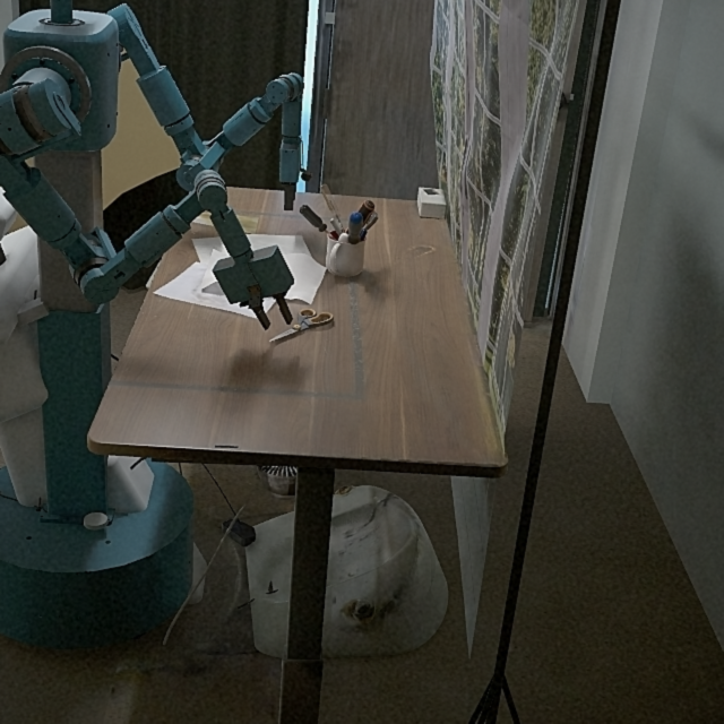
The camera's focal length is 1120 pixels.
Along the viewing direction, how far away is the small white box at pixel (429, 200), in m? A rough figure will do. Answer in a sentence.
The small white box at pixel (429, 200) appears at a camera distance of 3.2 meters.
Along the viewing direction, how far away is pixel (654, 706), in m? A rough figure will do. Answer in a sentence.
Pixel (654, 706) appears at a camera distance of 2.7 meters.
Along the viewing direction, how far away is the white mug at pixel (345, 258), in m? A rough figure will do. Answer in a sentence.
The white mug at pixel (345, 258) appears at a camera distance of 2.7 meters.
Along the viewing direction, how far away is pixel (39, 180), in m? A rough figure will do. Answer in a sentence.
Pixel (39, 180) appears at a camera distance of 2.1 meters.
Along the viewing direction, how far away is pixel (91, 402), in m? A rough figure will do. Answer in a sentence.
Pixel (91, 402) appears at a camera distance of 2.6 meters.
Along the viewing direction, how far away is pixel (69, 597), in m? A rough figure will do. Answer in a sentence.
Pixel (69, 597) appears at a camera distance of 2.6 meters.
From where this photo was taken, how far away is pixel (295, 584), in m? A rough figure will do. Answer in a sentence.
The z-distance from the camera to pixel (295, 584) is 2.1 meters.
